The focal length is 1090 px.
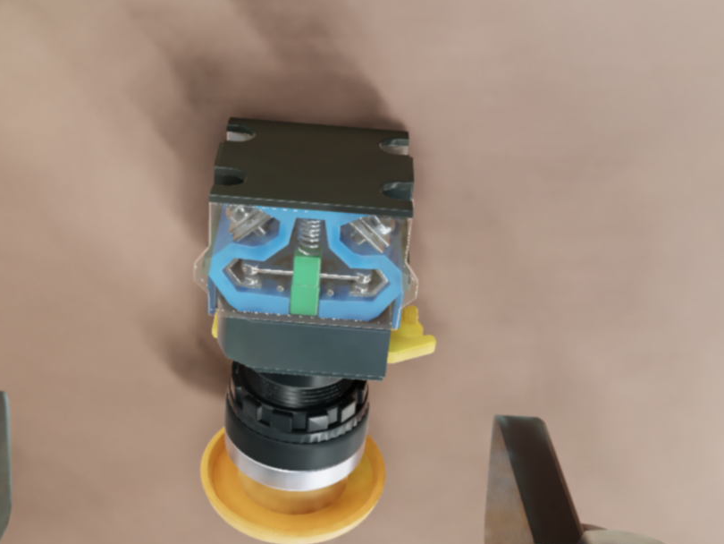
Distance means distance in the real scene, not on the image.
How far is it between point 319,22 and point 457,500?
0.129 m

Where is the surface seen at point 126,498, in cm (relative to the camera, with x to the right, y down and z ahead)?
(-5.8, 5.6, 26.9)

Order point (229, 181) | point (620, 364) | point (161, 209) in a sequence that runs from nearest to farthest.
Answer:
point (229, 181)
point (161, 209)
point (620, 364)

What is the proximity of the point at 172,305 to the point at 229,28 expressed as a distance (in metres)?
0.066

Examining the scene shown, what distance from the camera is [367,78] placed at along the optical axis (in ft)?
0.645

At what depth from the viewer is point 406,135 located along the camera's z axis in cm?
20.1

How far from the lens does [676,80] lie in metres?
0.196

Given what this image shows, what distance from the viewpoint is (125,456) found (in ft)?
0.853

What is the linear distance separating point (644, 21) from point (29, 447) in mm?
168

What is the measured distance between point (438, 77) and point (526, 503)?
9.1cm

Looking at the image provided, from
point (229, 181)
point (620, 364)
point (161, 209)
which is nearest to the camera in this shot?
point (229, 181)

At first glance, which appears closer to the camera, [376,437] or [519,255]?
[519,255]

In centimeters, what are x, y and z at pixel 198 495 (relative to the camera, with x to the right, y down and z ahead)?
(-4.0, 5.5, 26.8)

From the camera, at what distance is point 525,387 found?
0.799 feet

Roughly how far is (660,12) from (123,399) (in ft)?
0.465

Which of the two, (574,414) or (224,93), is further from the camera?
(574,414)

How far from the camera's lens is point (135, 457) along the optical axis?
260 millimetres

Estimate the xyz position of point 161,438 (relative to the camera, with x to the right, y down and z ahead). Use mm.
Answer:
(-47, 39, 256)

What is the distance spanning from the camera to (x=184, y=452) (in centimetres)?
25.9

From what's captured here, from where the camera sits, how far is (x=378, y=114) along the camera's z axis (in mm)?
201

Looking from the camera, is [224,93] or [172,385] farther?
[172,385]

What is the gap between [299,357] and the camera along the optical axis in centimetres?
19.6
